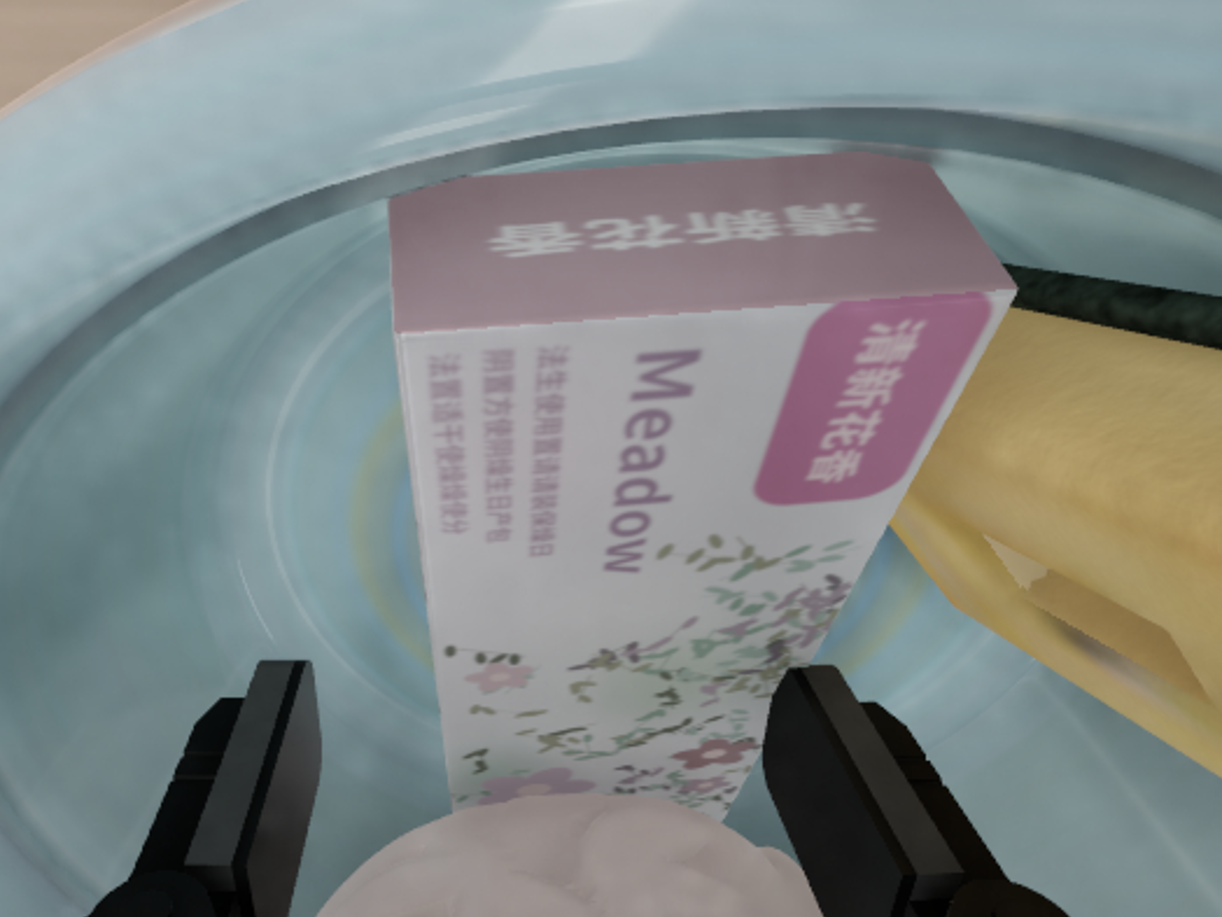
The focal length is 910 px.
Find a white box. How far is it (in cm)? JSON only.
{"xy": [791, 386], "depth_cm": 8.0}
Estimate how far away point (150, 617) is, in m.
0.161
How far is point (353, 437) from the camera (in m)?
0.161
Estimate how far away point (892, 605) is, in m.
0.174
